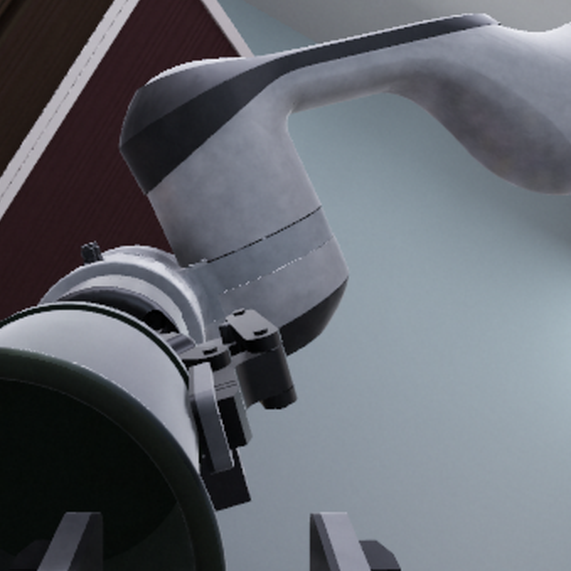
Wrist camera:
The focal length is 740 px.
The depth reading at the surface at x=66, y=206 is 135 cm.
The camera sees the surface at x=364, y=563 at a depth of 13 cm.
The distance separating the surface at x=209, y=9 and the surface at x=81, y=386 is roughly 147 cm.
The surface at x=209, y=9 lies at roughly 147 cm from the camera.
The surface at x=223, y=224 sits 41 cm from the camera.
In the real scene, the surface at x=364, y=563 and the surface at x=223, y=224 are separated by 29 cm, point to point.
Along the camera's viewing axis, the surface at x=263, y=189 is 41 cm out.
